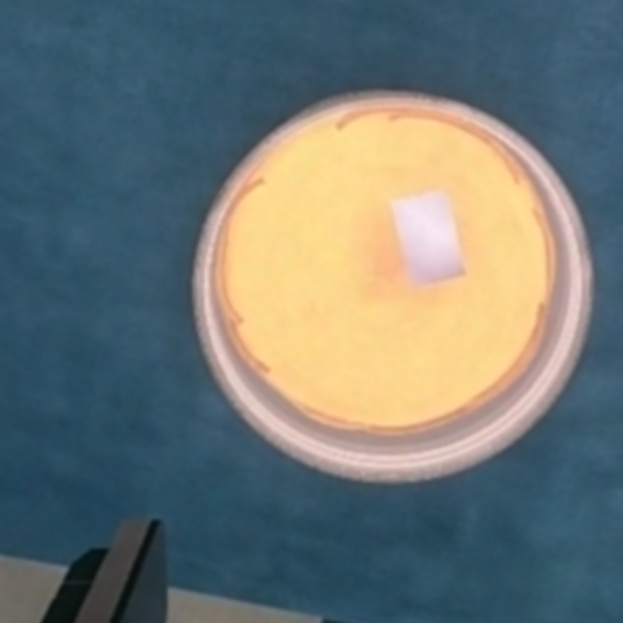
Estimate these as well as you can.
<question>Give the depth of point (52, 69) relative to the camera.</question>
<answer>about 25.0 cm</answer>
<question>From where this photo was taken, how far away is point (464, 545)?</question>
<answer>about 28.3 cm</answer>
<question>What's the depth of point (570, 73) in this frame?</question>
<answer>about 24.7 cm</answer>
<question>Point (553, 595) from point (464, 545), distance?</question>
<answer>about 3.2 cm</answer>
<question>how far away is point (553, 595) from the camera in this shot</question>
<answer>about 28.6 cm</answer>
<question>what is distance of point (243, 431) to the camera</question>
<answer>about 27.5 cm</answer>
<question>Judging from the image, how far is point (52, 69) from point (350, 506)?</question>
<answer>about 15.2 cm</answer>
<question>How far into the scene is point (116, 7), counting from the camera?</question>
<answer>about 24.5 cm</answer>
